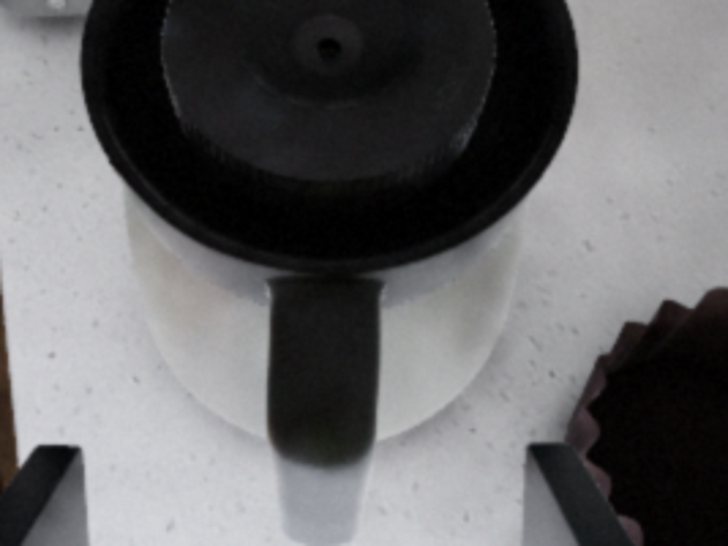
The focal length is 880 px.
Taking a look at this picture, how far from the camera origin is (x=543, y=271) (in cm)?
39.8

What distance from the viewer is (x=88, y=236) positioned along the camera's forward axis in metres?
0.394

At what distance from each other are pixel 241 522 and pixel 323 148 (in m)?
0.196

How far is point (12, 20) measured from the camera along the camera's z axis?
435 millimetres

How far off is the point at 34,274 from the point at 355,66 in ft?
0.729

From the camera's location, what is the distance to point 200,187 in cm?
23.1

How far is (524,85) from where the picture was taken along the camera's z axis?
0.801ft

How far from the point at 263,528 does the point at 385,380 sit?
0.105 metres

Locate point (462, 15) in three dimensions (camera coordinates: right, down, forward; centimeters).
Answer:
(2.6, -6.7, 22.7)

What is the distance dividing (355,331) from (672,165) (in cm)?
26.8

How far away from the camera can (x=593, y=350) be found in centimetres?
38.6

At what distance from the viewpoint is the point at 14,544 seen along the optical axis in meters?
0.107

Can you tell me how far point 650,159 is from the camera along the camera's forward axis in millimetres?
422

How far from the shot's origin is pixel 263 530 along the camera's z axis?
0.352 metres

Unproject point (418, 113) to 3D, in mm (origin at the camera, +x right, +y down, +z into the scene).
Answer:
(13, -39, 215)

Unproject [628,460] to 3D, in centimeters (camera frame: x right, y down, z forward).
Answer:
(10.8, 7.6, 36.9)
